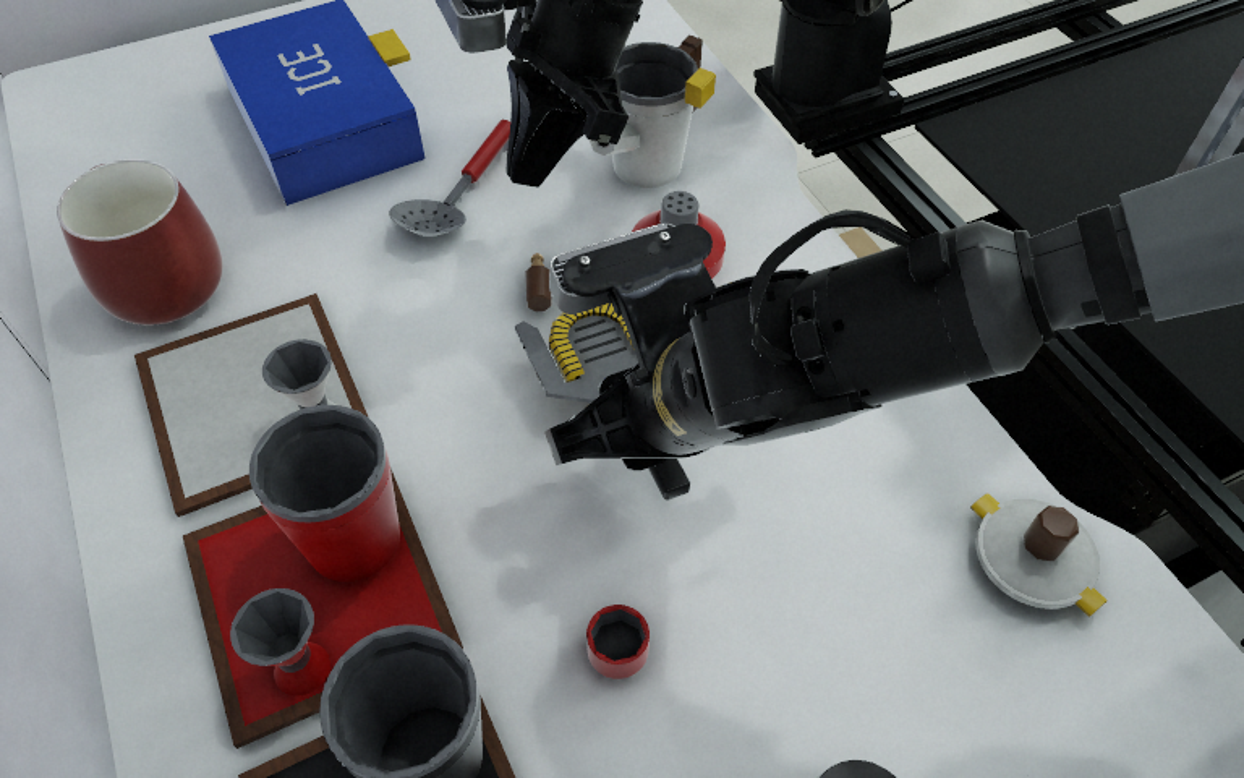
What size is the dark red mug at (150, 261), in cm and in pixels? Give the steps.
Real size ≈ 11.7 cm
Edges: (101, 163), (179, 319)
Apparent size = √((179 - 101)² + (319 - 163)²) = 174 px
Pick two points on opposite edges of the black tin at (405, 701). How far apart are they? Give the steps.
Real size ≈ 7.3 cm
Edges: (320, 701), (481, 701)
Apparent size = 481 - 320 = 161 px
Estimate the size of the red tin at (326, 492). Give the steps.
Real size ≈ 10.7 cm
Edges: (299, 410), (356, 579)
Apparent size = √((356 - 299)² + (579 - 410)²) = 178 px
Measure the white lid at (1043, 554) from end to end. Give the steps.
Real size ≈ 7.2 cm
Edges: (975, 542), (1099, 564)
Apparent size = √((1099 - 975)² + (564 - 542)²) = 126 px
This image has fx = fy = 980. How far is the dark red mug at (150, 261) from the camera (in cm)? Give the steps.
Depth = focal length × real size / apparent size = 980 × 11.7 / 174 = 65.9 cm
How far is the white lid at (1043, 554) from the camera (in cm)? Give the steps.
Depth = focal length × real size / apparent size = 980 × 7.2 / 126 = 56.0 cm
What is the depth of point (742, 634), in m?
0.572
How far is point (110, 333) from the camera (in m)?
0.704
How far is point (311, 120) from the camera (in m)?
0.764
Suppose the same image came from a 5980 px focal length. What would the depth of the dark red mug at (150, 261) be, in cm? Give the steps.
Depth = focal length × real size / apparent size = 5980 × 11.7 / 174 = 402.1 cm
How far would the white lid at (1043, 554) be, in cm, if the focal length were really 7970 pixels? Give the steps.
Depth = focal length × real size / apparent size = 7970 × 7.2 / 126 = 455.4 cm
